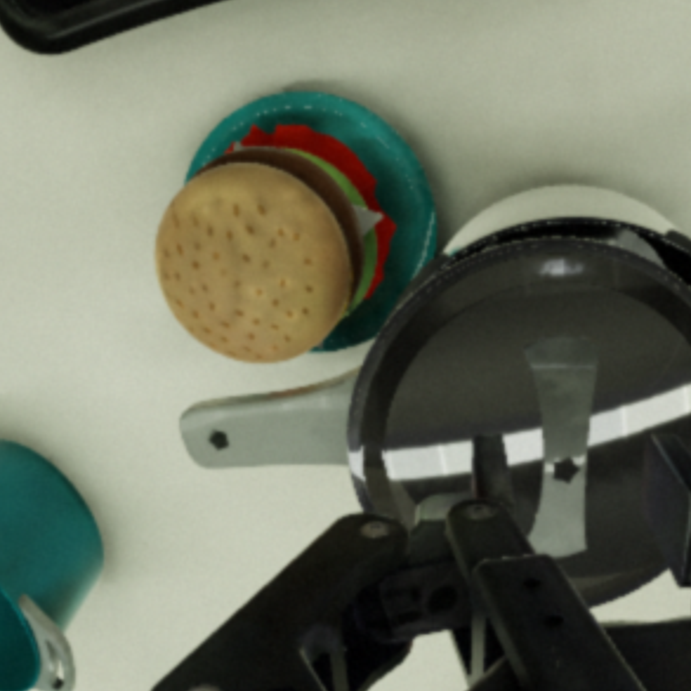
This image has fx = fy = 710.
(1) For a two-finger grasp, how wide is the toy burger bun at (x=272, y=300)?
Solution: Approximately 63 millimetres.
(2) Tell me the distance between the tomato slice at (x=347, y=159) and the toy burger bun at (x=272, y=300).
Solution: Approximately 59 millimetres.
